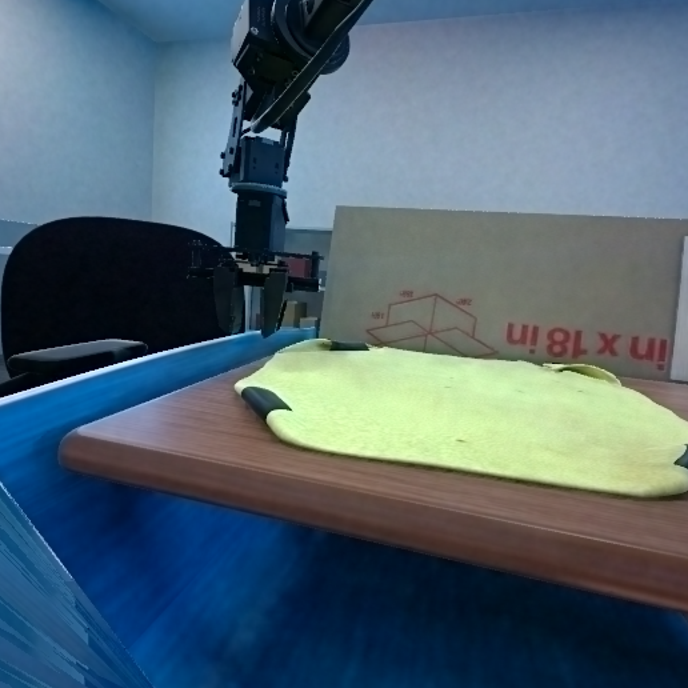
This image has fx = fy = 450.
The straight-line distance between the yellow cloth at (x=350, y=407) and the spot at (x=232, y=572) is 22.0 centimeters.
As far as I can tell, the yellow cloth at (x=350, y=407) is 26.7 centimeters from the camera.
The distance between the lens and the spot at (x=524, y=316) is 47.9 centimeters.
Weighing the spot at (x=391, y=347) against the spot at (x=107, y=582) for camera distance, the nearer is the spot at (x=107, y=582).
Looking at the spot at (x=232, y=572) and the spot at (x=59, y=646), what sits nearer the lens is the spot at (x=59, y=646).
The nearer to the camera, of the spot at (x=280, y=294) and the spot at (x=36, y=418), is the spot at (x=36, y=418).
